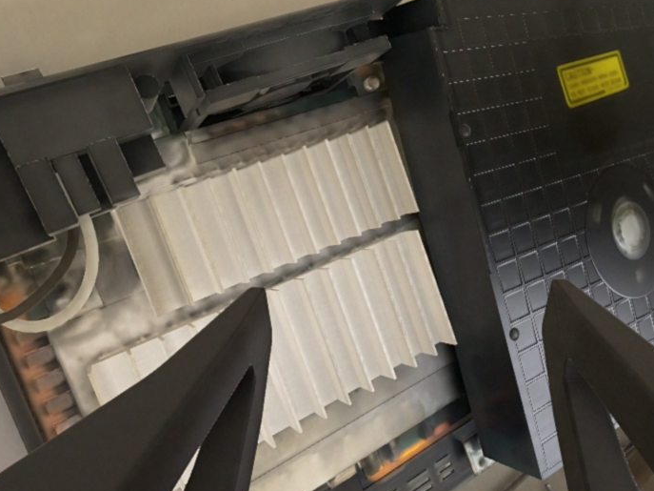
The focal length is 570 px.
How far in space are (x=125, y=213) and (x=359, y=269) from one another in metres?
0.075

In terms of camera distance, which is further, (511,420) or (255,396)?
(511,420)

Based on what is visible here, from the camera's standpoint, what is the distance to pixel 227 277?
0.176m

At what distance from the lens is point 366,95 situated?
0.663 ft

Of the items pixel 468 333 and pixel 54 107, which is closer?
pixel 54 107

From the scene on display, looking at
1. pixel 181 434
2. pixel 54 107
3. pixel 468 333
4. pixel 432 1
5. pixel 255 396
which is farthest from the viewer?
pixel 468 333

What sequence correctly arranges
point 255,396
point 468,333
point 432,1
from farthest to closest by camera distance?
point 468,333, point 432,1, point 255,396

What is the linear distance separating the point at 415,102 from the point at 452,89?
1.6 centimetres

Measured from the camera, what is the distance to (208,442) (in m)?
0.101

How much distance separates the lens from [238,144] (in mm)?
185

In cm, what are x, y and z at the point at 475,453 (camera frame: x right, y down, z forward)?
(5.6, 7.8, 21.4)

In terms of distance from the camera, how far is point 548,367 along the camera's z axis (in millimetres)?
106

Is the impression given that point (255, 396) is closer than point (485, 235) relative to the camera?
Yes

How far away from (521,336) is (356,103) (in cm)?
9.8

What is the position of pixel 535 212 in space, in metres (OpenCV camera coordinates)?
(0.071, -0.011, 0.186)

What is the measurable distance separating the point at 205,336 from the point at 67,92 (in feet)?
0.271

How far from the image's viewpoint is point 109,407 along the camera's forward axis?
0.074 meters

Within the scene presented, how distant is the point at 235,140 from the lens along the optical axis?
0.184m

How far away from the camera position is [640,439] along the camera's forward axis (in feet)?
0.227

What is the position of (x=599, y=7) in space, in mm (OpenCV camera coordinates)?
(105, -92, 206)

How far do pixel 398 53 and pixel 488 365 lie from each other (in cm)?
10.9

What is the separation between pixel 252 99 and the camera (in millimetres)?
185

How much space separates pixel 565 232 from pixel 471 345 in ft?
0.169
